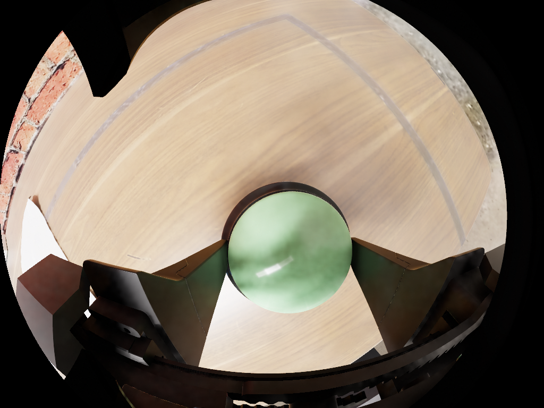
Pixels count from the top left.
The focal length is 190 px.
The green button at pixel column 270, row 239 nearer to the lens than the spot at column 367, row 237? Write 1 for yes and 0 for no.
1
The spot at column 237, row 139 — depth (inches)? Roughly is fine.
Around 7 in
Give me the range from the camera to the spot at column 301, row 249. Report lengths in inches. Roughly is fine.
Around 3 in
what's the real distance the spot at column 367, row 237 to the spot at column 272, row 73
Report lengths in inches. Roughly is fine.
Around 9 in
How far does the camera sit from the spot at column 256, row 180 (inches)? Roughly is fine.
Around 7 in
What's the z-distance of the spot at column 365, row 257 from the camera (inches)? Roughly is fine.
Around 3 in
